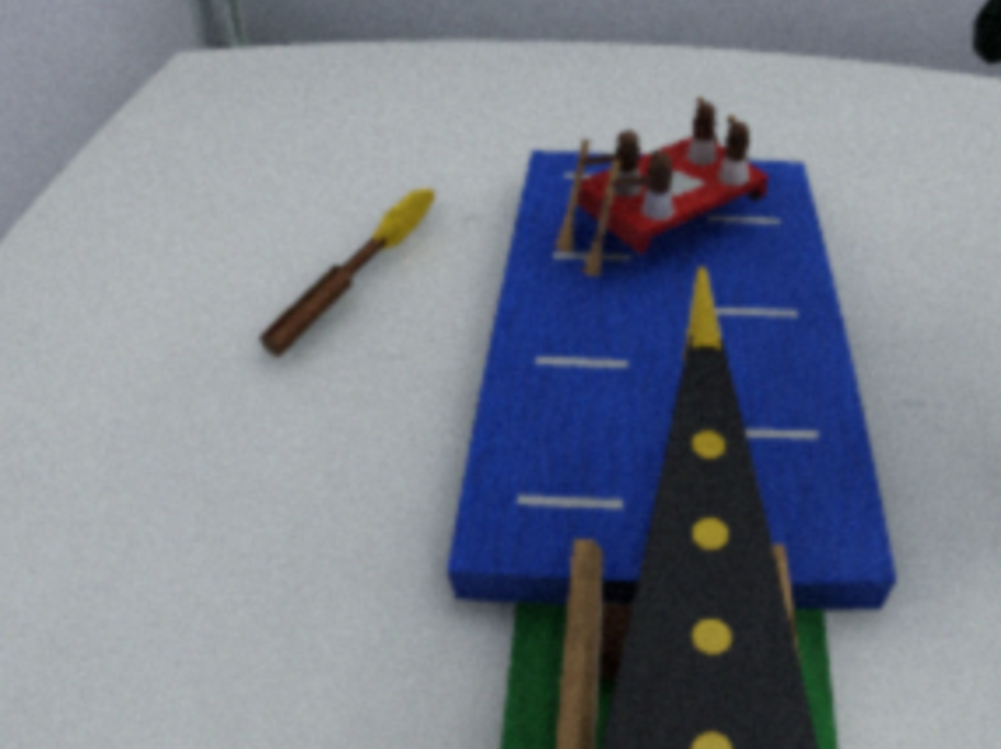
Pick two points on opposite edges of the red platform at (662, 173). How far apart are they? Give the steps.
True size ≈ 7.6 cm
Opposite edges: (563, 221), (748, 133)
Apparent size = √((748 − 563)² + (221 − 133)²) = 205 px
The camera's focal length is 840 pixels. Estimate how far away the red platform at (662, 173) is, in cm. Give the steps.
Depth = focal length × true size / apparent size = 840 × 7.6 / 205 = 31.1 cm
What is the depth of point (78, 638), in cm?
20.9
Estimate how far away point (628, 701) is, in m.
0.134
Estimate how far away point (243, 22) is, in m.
0.556
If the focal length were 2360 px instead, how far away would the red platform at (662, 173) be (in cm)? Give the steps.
Depth = focal length × true size / apparent size = 2360 × 7.6 / 205 = 87.5 cm
